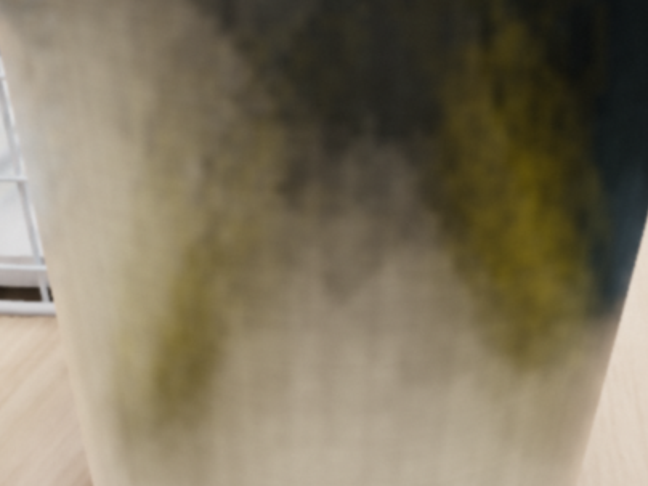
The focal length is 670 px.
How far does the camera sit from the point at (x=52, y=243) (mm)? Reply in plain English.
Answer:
Roughly 78 millimetres from the viewpoint.
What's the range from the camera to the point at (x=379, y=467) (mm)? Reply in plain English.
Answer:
Estimated at 73 millimetres.
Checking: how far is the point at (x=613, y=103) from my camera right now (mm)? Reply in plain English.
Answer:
Around 59 millimetres.
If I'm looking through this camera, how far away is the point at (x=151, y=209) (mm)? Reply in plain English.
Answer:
About 62 millimetres from the camera.
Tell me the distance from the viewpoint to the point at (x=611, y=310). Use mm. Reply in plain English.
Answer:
Maybe 79 millimetres.
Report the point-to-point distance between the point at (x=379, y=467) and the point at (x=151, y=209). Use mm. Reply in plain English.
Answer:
I'd say 37 millimetres.
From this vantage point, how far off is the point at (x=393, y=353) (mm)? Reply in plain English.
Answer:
Looks like 65 millimetres.
